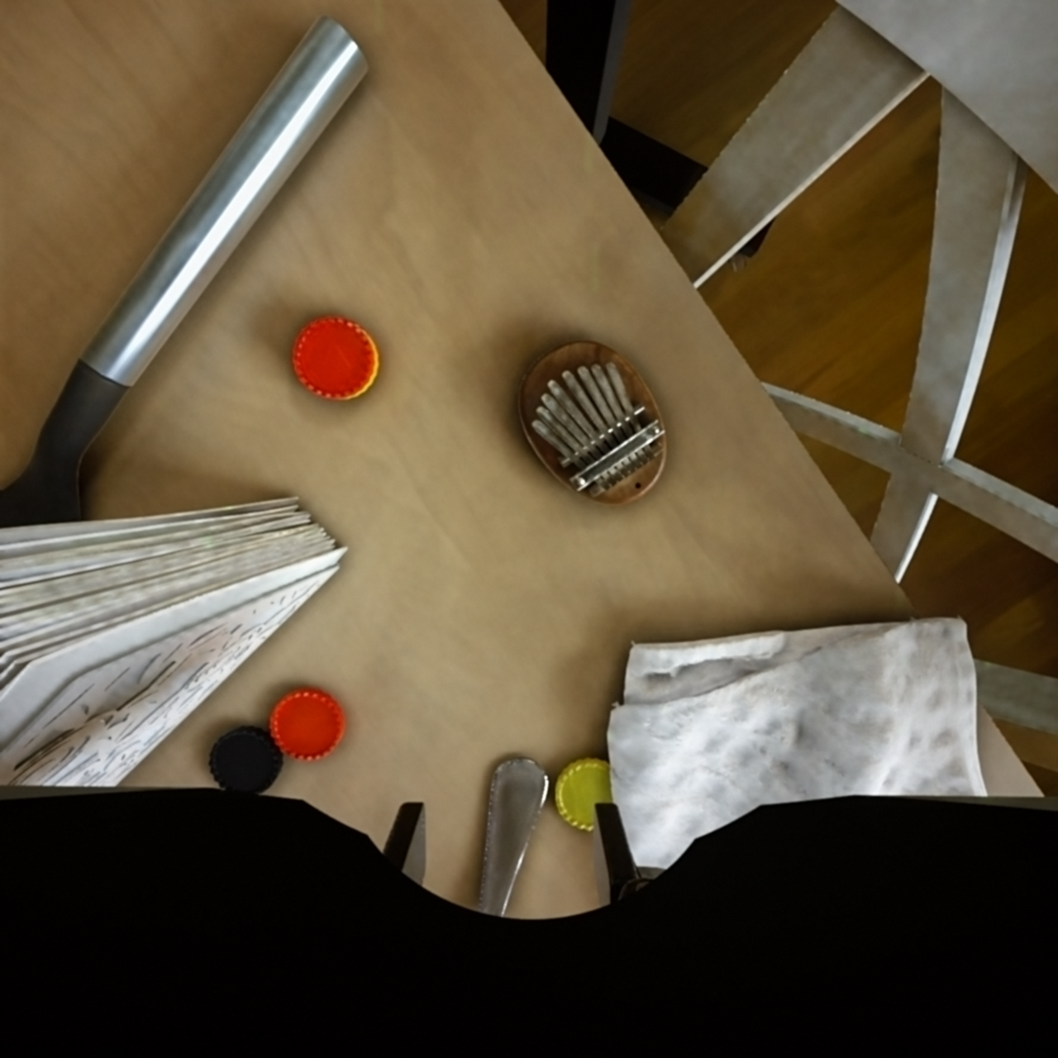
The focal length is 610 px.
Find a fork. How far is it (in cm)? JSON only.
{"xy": [513, 785], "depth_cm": 27.8}
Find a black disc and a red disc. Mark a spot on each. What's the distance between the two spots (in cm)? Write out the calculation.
Black disc: at (259, 763), depth ~ 27.6 cm
Red disc: at (320, 724), depth ~ 27.4 cm
Gap in the image plane ~ 3.4 cm
Depth gap = 27.6 - 27.4 = 0.2 cm
Straight-line distance = sqrt(gap in the image plane**2 + depth gap**2) = sqrt(3.4**2 + 0.2**2) = 3.4 cm
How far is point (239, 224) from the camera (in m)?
0.236
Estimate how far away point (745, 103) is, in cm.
94.5
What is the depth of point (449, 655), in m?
0.275
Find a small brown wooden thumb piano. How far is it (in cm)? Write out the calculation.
Location: (583, 384)
Opposite edges: (546, 352), (642, 495)
Span in the image = sqrt((642 - 546)**2 + (495 - 352)**2) = 172 px
Physical span ~ 6.9 cm
Depth = focal length * physical span / span in the image = 610 * 6.9 / 172 = 24.5 cm
